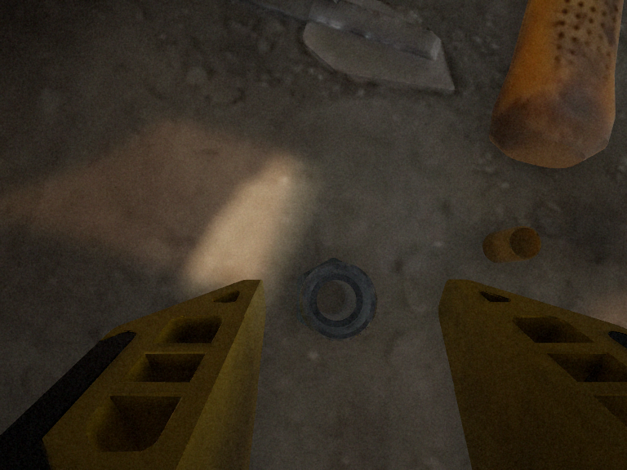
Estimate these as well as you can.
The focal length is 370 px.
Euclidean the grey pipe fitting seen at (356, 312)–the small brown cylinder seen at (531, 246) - 2.6 in
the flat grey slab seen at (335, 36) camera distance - 5.6 in
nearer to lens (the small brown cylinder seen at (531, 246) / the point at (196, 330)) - the point at (196, 330)
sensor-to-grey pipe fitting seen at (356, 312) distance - 4.2 in
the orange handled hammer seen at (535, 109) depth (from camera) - 4.6 in
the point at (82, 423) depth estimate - 2.0 in
